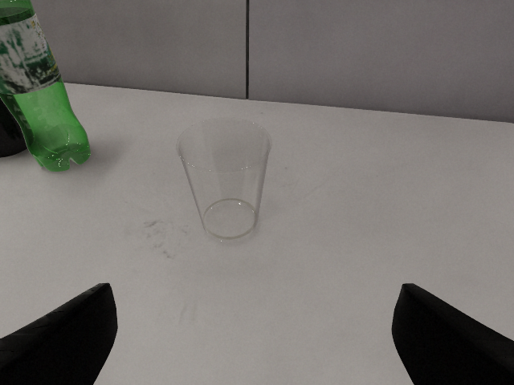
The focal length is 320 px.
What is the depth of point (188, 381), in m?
0.22
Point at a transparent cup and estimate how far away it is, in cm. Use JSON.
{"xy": [225, 180], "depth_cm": 23.8}
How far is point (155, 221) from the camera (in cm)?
32.1
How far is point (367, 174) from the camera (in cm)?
37.7
